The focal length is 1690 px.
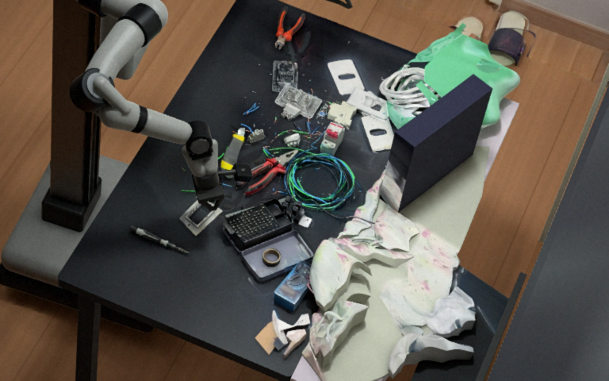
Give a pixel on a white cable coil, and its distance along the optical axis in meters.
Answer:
(384, 83), 4.551 meters

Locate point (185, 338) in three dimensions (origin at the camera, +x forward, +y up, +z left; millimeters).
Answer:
(4038, -354, 283)

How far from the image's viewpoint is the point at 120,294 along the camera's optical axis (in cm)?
406.6

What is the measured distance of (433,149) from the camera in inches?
166.43

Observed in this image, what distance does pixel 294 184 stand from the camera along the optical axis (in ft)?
14.259

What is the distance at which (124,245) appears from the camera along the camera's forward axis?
13.642ft

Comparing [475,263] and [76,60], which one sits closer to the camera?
[76,60]

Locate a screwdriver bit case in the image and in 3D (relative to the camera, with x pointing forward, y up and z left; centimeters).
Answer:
(296,248), at (421.7, -14.4, 1.9)

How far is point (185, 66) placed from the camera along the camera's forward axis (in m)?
5.625

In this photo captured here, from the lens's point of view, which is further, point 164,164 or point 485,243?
point 485,243

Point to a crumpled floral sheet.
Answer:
[365,276]

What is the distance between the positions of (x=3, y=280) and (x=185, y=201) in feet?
2.899

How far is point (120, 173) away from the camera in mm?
5058

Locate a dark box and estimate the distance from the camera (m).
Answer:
[434, 147], 4.225 m

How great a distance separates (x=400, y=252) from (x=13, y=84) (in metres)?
1.789

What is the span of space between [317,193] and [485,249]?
112.2 cm

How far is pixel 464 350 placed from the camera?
404.5cm

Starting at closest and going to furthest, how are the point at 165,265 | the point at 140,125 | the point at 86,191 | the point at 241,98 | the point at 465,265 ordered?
the point at 140,125 → the point at 165,265 → the point at 241,98 → the point at 86,191 → the point at 465,265

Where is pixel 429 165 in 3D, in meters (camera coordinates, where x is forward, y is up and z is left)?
(4.277, 0.063, -0.316)

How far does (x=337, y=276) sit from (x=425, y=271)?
261 millimetres

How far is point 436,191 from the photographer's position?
438.4 cm

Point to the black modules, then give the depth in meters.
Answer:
(296, 217), 4.258 meters
